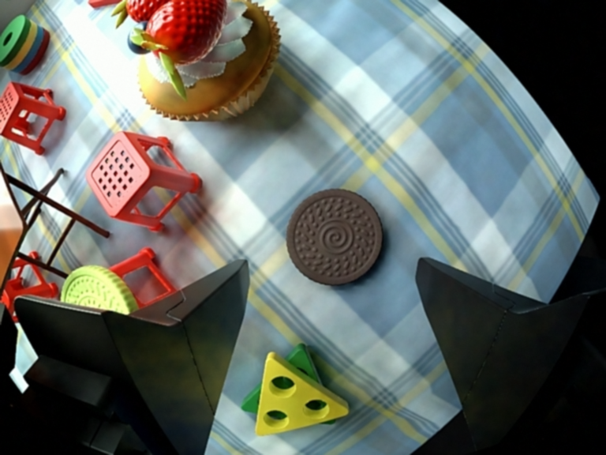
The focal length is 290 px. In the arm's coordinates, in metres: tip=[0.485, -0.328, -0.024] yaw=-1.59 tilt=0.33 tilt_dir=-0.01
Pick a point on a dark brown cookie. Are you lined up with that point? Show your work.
Dark brown cookie: at (330, 237)
Where the gripper would land: (330, 263)
Offset right in the picture ≈ 0.001 m
Offset up in the picture ≈ 0.012 m
Picture right, in the arm's axes = (cos(yaw), sin(yaw)) = (cos(-1.59), sin(-1.59)) = (-0.019, -1.000)
Picture up, in the arm's axes = (-sin(yaw), cos(yaw)) = (1.000, -0.019)
Move = offset right * picture right + offset up * picture up = 0.001 * (-0.019, -1.000) + 0.012 * (1.000, -0.019) = (0.012, -0.001) m
Goal = tip + move = (0.485, -0.328) + (0.012, -0.001) = (0.497, -0.329) m
Length of the move = sqrt(0.012^2 + (-0.001)^2) = 0.012 m
Lined up (within 0.02 m)? 0.012 < 0.02, so yes
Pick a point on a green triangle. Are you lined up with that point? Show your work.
Green triangle: at (301, 361)
Where the gripper would land: (330, 263)
Offset right in the picture ≈ -0.013 m
Offset up in the picture ≈ -0.050 m
Picture right, in the arm's axes = (cos(yaw), sin(yaw)) = (cos(-1.59), sin(-1.59)) = (-0.019, -1.000)
Picture up, in the arm's axes = (-sin(yaw), cos(yaw)) = (1.000, -0.019)
Move = offset right * picture right + offset up * picture up = -0.013 * (-0.019, -1.000) + (-0.050) * (1.000, -0.019) = (-0.050, 0.014) m
Goal = tip + move = (0.485, -0.328) + (-0.050, 0.014) = (0.435, -0.314) m
Length of the move = sqrt((-0.050)^2 + 0.014^2) = 0.052 m
Lined up (within 0.02 m)? 0.052 >= 0.02, so no
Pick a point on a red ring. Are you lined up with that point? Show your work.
Red ring: at (46, 38)
Where the gripper would land: (330, 263)
Offset right in the picture ≈ -0.221 m
Offset up in the picture ≈ 0.172 m
Picture right, in the arm's axes = (cos(yaw), sin(yaw)) = (cos(-1.59), sin(-1.59)) = (-0.019, -1.000)
Picture up, in the arm's axes = (-sin(yaw), cos(yaw)) = (1.000, -0.019)
Move = offset right * picture right + offset up * picture up = -0.221 * (-0.019, -1.000) + 0.172 * (1.000, -0.019) = (0.176, 0.218) m
Goal = tip + move = (0.485, -0.328) + (0.176, 0.218) = (0.661, -0.110) m
Length of the move = sqrt(0.176^2 + 0.218^2) = 0.280 m
Lined up (within 0.02 m)? 0.280 >= 0.02, so no
